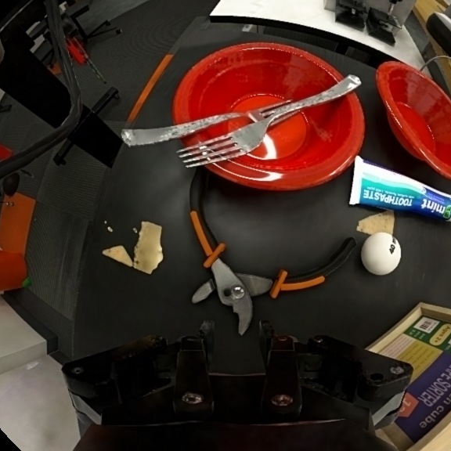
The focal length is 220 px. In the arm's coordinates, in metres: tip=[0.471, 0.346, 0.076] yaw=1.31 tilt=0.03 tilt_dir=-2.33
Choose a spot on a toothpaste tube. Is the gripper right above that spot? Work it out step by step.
Toothpaste tube: pixel (378, 189)
Where the gripper would land: (238, 317)
Gap right in the picture ≈ 0.139 m
Gap up in the picture ≈ 0.119 m
Picture right, in the arm's axes = (cos(yaw), sin(yaw)) = (cos(1.31), sin(1.31)) = (0.258, 0.966)
Picture up, in the arm's axes = (-sin(yaw), cos(yaw)) = (-0.966, 0.258)
Move = gap right · picture right + gap up · picture up = 0.139 · (0.258, 0.966) + 0.119 · (-0.966, 0.258) = (-0.079, 0.165) m
New position = tip + move = (0.471, 0.346) + (-0.079, 0.165) = (0.392, 0.511) m
Length of the move = √((-0.079)² + 0.165²) = 0.183 m
Lined up (within 0.02 m)? 0.183 ≥ 0.02, so no
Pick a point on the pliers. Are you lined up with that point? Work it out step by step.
Pliers: pixel (237, 283)
Where the gripper would land: (238, 317)
Gap right in the picture ≈ -0.001 m
Gap up in the picture ≈ 0.033 m
Picture right, in the arm's axes = (cos(yaw), sin(yaw)) = (cos(1.31), sin(1.31)) = (0.258, 0.966)
Picture up, in the arm's axes = (-sin(yaw), cos(yaw)) = (-0.966, 0.258)
Move = gap right · picture right + gap up · picture up = -0.001 · (0.258, 0.966) + 0.033 · (-0.966, 0.258) = (-0.032, 0.008) m
New position = tip + move = (0.471, 0.346) + (-0.032, 0.008) = (0.439, 0.354) m
Length of the move = √((-0.032)² + 0.008²) = 0.033 m
Lined up (within 0.02 m)? 0.033 ≥ 0.02, so no
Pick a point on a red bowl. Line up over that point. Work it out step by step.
Red bowl: pixel (427, 138)
Where the gripper would land: (238, 317)
Gap right in the picture ≈ 0.270 m
Gap up in the picture ≈ 0.209 m
Picture right, in the arm's axes = (cos(yaw), sin(yaw)) = (cos(1.31), sin(1.31)) = (0.258, 0.966)
Picture up, in the arm's axes = (-sin(yaw), cos(yaw)) = (-0.966, 0.258)
Move = gap right · picture right + gap up · picture up = 0.270 · (0.258, 0.966) + 0.209 · (-0.966, 0.258) = (-0.132, 0.315) m
New position = tip + move = (0.471, 0.346) + (-0.132, 0.315) = (0.339, 0.661) m
Length of the move = √((-0.132)² + 0.315²) = 0.342 m
Lined up before moving (within 0.02 m)? 0.342 ≥ 0.02, so no
